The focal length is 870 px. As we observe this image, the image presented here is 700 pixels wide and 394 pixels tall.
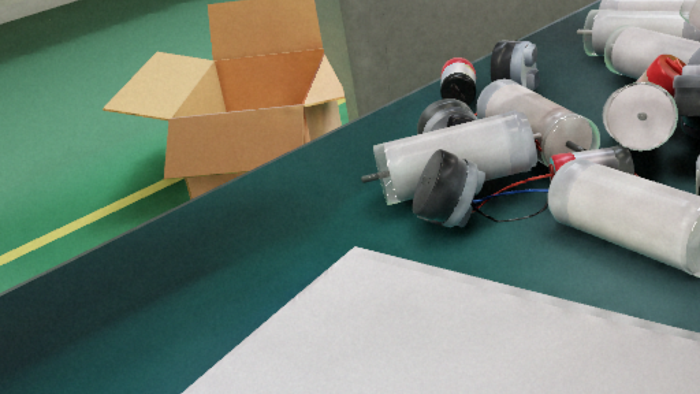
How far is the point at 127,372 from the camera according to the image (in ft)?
0.771

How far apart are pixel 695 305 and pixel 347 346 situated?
3.51 inches

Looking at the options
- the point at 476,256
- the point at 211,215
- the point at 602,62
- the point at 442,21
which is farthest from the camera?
the point at 442,21

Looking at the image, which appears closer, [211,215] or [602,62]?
[211,215]

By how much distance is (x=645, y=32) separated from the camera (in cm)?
34.6

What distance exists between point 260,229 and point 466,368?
4.27 inches

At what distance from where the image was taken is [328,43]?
0.597 meters

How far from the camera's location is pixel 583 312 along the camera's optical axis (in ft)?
0.728

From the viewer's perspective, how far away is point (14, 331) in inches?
10.32

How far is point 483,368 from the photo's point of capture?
0.677 ft

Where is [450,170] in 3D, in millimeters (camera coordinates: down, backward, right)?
(-8, -260, 30)

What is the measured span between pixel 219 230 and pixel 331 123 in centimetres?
185.4

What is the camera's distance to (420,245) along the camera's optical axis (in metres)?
0.268

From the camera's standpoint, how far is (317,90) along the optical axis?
1907 mm

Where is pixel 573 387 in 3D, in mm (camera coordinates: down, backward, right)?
(43, -196, 50)

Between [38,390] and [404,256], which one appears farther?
[404,256]

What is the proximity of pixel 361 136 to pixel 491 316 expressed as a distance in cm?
14.1
